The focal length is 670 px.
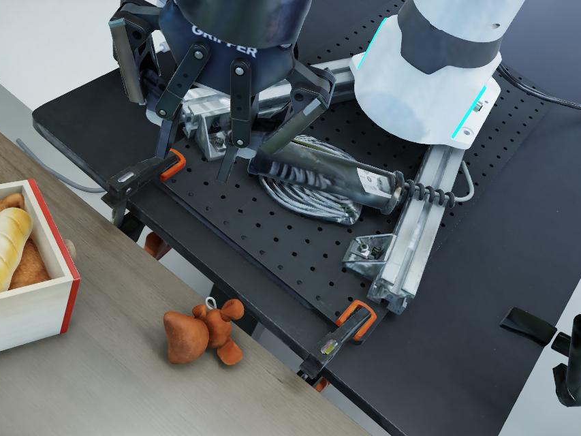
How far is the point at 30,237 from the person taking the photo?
0.602 metres

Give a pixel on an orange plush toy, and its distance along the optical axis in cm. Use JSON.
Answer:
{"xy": [189, 332], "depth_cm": 59.8}

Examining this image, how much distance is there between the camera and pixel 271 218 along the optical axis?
2.424ft

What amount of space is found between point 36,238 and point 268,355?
9.60 inches

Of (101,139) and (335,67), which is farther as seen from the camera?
(335,67)

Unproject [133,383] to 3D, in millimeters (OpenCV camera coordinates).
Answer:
(-141, 149, 599)

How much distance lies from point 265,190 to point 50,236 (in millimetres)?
265

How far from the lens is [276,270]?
0.698 meters

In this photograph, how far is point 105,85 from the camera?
0.807m

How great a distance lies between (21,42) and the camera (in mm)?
1853

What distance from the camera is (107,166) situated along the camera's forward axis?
73.1 cm

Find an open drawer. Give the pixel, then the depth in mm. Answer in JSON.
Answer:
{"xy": [31, 311], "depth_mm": 550}

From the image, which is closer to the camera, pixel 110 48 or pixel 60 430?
pixel 60 430

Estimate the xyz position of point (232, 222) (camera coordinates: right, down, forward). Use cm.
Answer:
(-6.2, 0.5, 72.0)

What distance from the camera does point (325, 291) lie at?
69.9cm

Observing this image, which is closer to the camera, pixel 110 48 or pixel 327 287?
pixel 327 287

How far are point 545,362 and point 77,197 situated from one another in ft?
4.523

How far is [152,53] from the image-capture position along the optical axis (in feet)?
1.409

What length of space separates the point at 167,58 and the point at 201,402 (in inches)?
18.24
